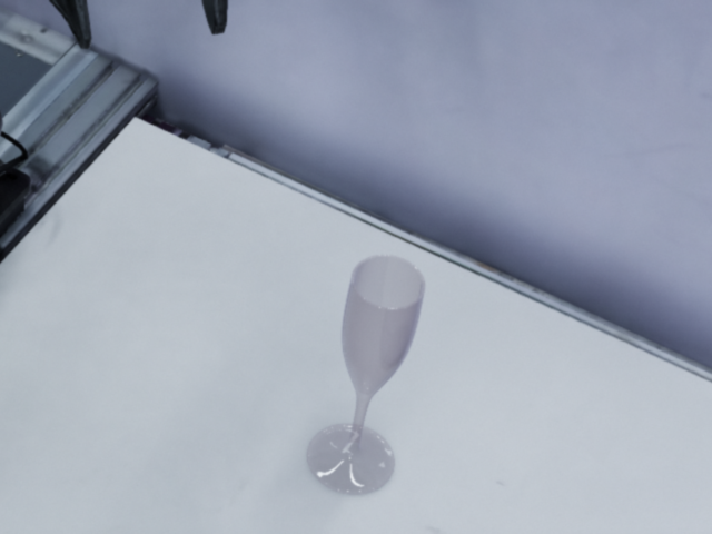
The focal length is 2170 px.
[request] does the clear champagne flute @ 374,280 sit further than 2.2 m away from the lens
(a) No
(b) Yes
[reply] (a)
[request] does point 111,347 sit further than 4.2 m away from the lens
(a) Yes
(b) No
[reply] (b)
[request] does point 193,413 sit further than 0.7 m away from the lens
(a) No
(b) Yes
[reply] (b)
